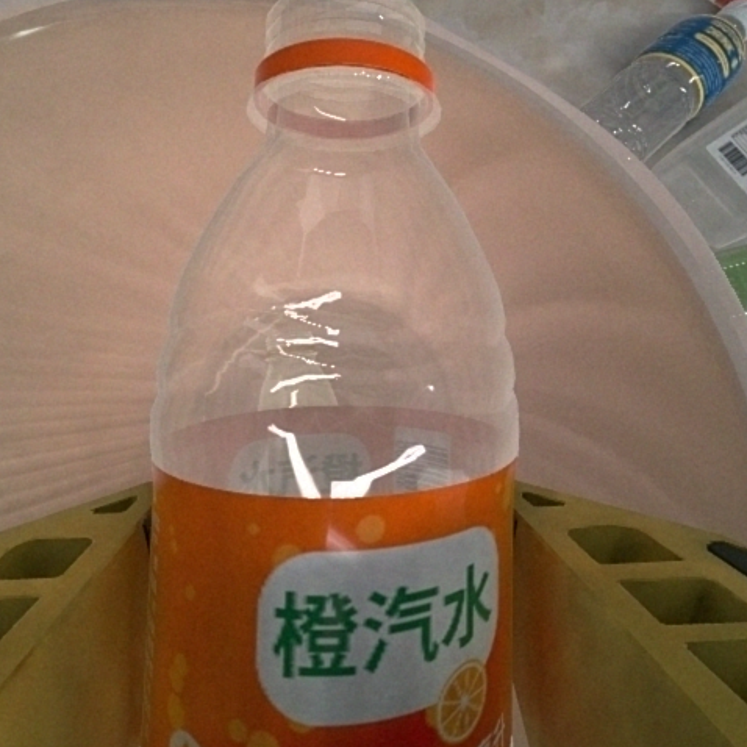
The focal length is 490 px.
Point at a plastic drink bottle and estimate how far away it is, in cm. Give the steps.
Pixel: (643, 116)
Endpoints: (647, 46), (704, 108)
Size in pixels = √((704 − 647)² + (108 − 46)²) = 84 px
Physical size ≈ 6.2 cm
Depth = focal length × physical size / size in pixels = 490 × 6.2 / 84 = 36.2 cm
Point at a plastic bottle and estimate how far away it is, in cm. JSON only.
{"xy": [355, 497], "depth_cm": 5.3}
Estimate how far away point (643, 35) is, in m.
0.415
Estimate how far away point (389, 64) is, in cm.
6.8
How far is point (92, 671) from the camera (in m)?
0.058
